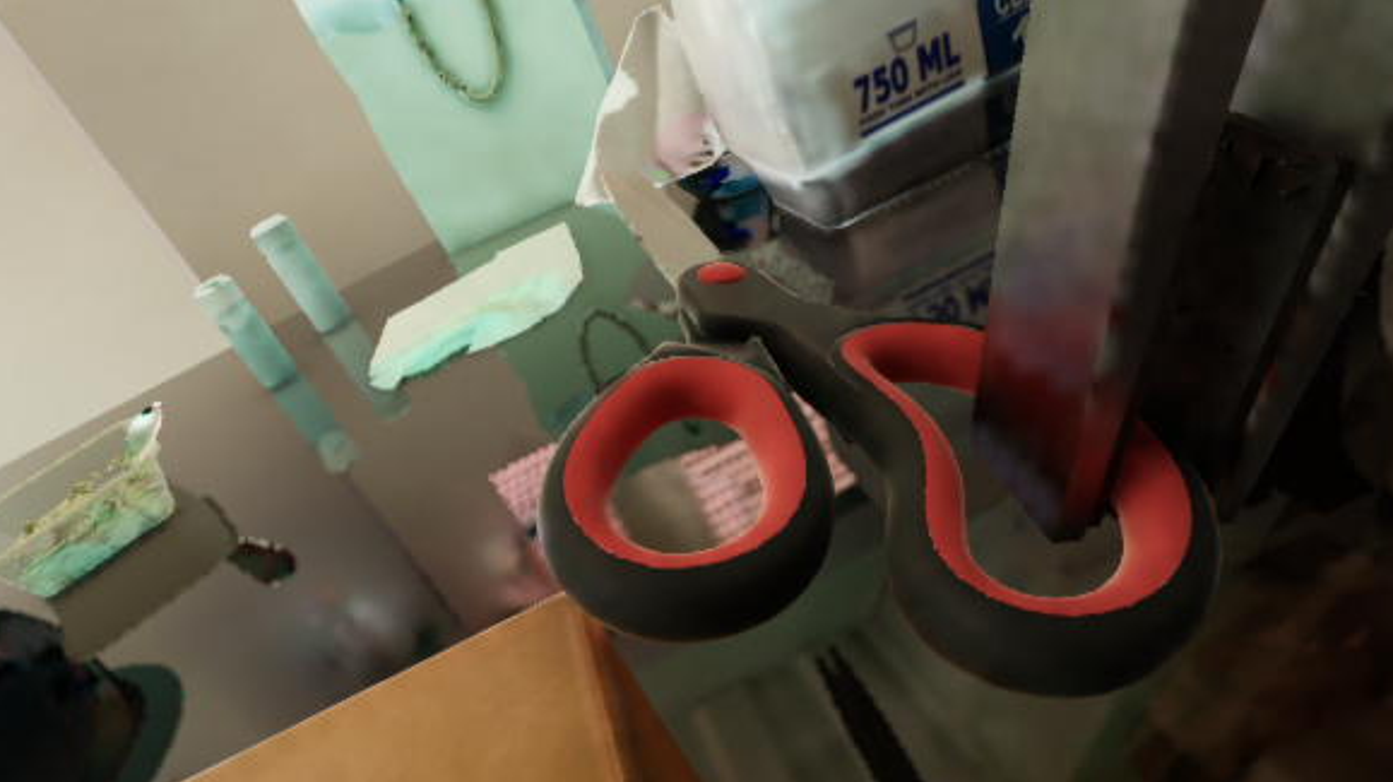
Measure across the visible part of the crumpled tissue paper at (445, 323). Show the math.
Real span ≈ 16.6 cm
Endpoints: (370, 361), (579, 257)
Span in pixels = sqrt((579 - 370)^2 + (361 - 257)^2) = 233 px
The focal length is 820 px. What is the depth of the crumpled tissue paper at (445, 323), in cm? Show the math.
Distance from the camera = focal length * real span / span in pixels = 820 * 16.6 / 233 = 58.4 cm
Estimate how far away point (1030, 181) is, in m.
0.095
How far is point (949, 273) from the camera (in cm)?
33.8
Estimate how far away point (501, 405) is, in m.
0.423
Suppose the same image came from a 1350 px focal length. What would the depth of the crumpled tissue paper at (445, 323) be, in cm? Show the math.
Distance from the camera = focal length * real span / span in pixels = 1350 * 16.6 / 233 = 96.2 cm
